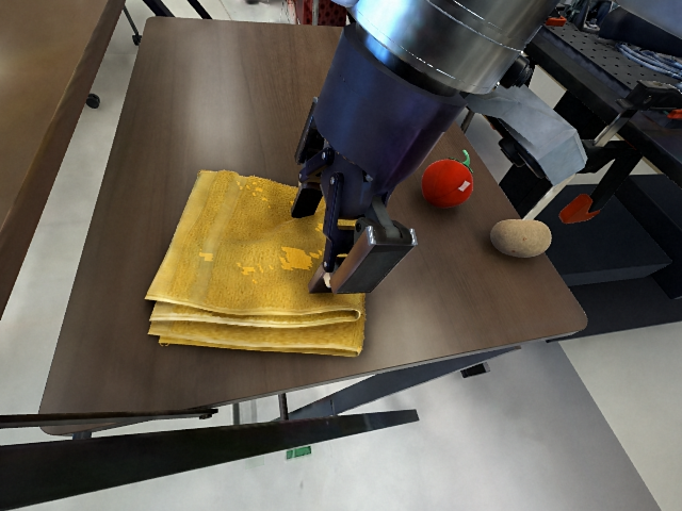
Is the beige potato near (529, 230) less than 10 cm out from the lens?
No.

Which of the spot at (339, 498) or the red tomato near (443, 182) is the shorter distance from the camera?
The red tomato near (443, 182) is closest.

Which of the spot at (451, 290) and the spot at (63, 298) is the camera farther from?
The farther one is the spot at (63, 298).

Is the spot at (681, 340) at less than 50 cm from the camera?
No.

